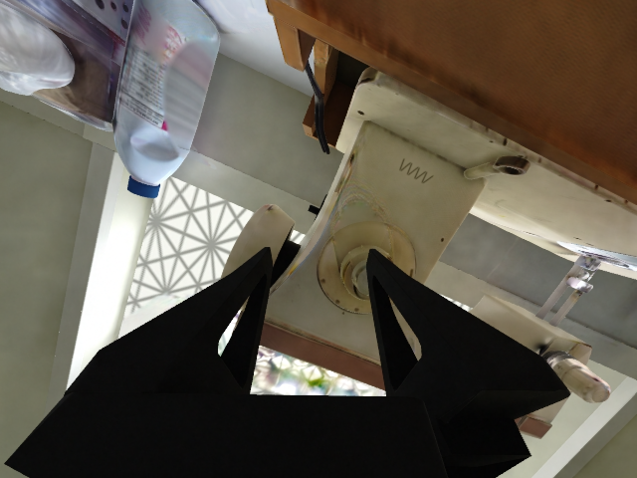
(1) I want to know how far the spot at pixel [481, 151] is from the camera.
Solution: 12 cm
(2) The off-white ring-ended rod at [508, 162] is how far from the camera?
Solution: 11 cm
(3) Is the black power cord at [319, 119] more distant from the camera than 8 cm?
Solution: yes
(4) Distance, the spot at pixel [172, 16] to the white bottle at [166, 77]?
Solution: 6 cm
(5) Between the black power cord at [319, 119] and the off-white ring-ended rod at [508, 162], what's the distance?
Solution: 14 cm
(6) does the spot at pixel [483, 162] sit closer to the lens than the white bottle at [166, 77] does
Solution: yes
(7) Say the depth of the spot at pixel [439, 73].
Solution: 8 cm
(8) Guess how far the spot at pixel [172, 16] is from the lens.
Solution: 22 cm
